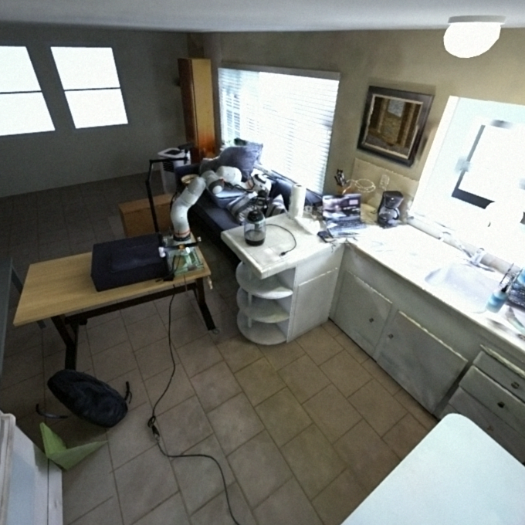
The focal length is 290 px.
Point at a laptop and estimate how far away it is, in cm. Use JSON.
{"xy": [338, 208], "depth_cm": 240.1}
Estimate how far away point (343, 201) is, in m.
2.395
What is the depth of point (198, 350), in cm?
246.0
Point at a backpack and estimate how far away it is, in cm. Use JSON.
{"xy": [72, 394], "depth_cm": 168.2}
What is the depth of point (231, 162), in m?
3.755
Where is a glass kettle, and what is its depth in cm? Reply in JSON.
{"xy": [255, 232], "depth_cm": 204.0}
